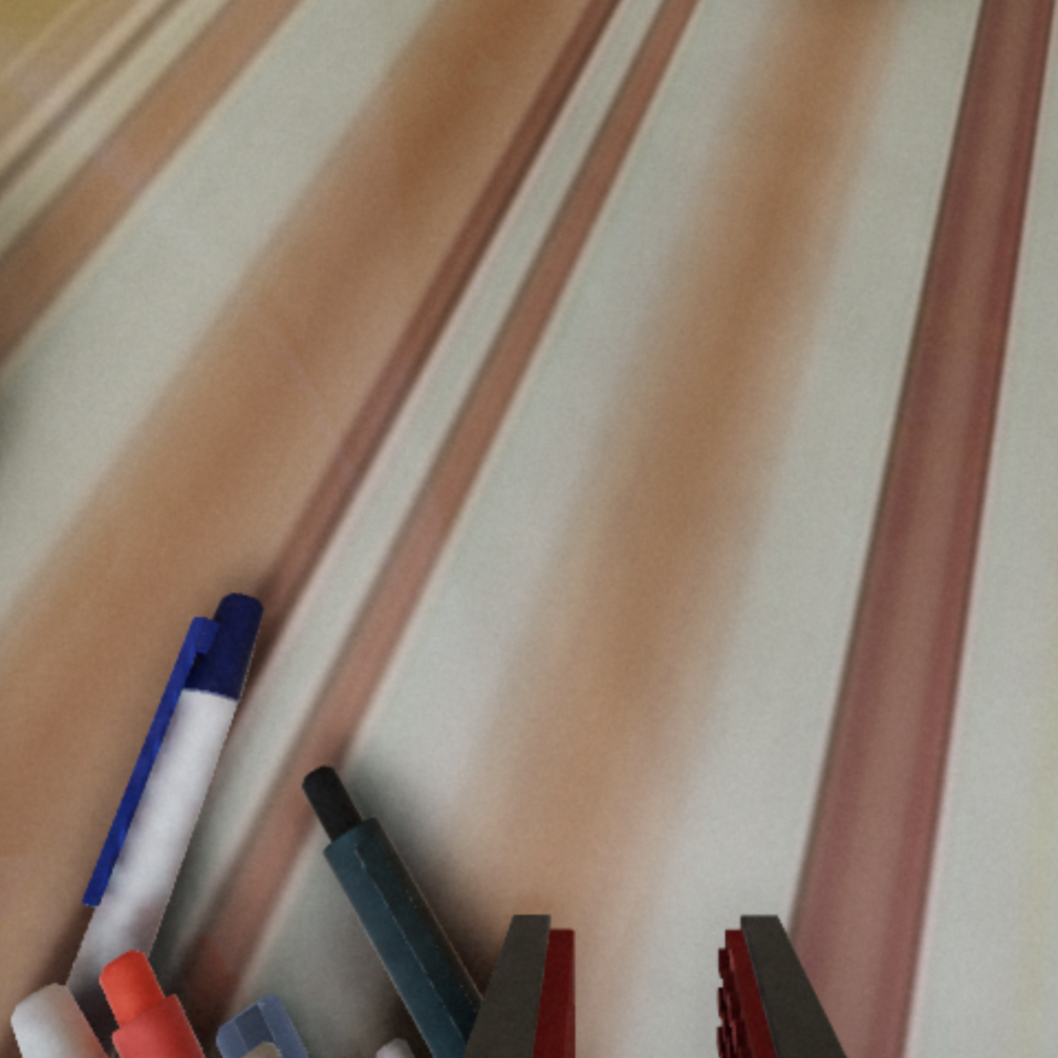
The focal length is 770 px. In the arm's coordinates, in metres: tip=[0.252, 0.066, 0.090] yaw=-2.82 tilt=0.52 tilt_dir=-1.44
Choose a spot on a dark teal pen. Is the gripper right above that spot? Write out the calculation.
Dark teal pen: pixel (441, 1006)
Where the gripper would land: (613, 979)
Gap right in the image ≈ -0.027 m
Gap up in the image ≈ -0.003 m
Image right, in the arm's axes = (cos(yaw), sin(yaw)) = (cos(-2.82), sin(-2.82)) = (-0.949, -0.316)
Image up, in the arm's axes = (-sin(yaw), cos(yaw)) = (0.316, -0.949)
Move = gap right × image right + gap up × image up = -0.027 × (-0.949, -0.316) + (-0.003) × (0.316, -0.949) = (0.025, 0.011) m
Goal = tip + move = (0.252, 0.066) + (0.025, 0.011) = (0.277, 0.077) m
Length of the move = √(0.025² + 0.011²) = 0.027 m
Lined up (within 0.02 m)? 0.027 ≥ 0.02, so no
